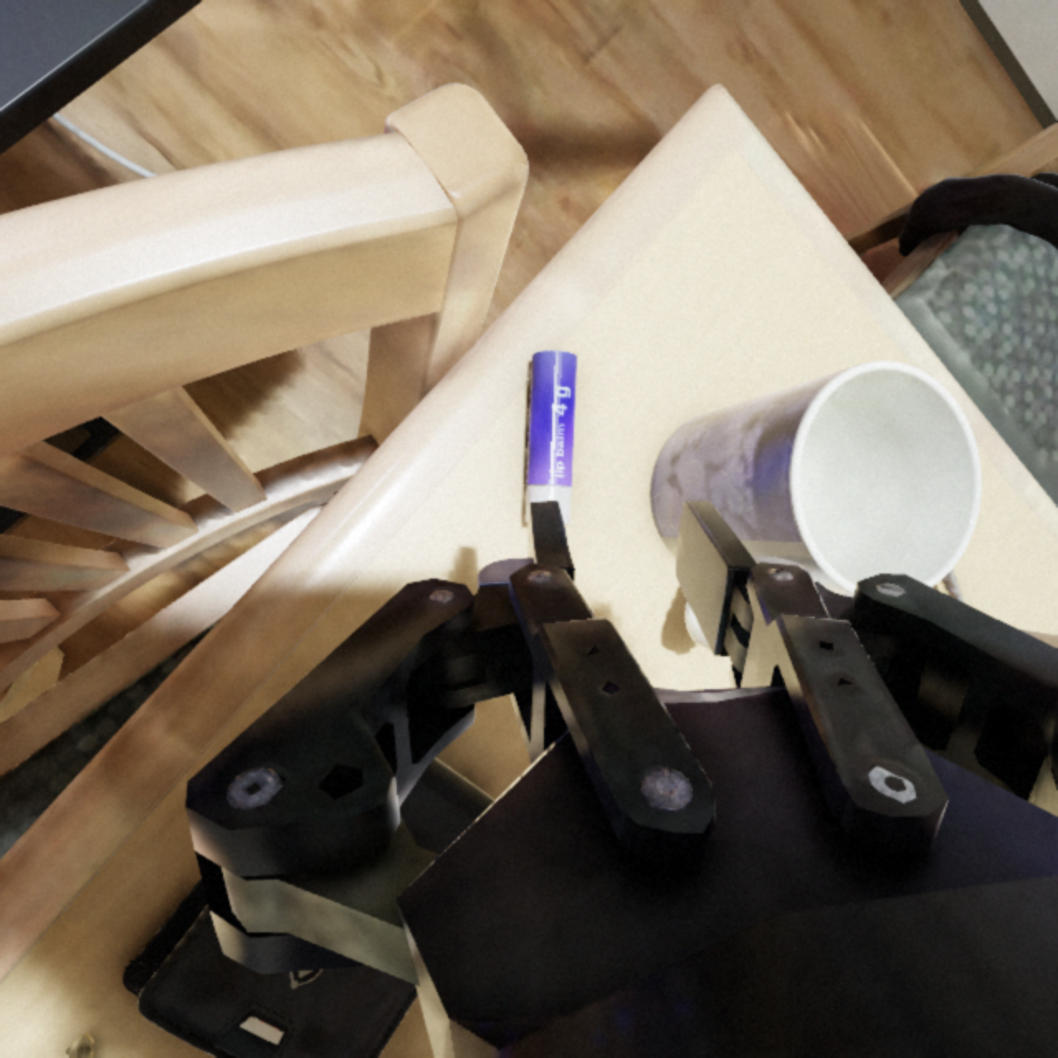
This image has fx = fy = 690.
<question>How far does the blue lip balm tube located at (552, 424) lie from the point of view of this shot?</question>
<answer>about 0.265m</answer>
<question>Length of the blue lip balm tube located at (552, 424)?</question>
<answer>about 0.046m</answer>
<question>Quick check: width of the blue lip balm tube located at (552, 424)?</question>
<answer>about 0.018m</answer>
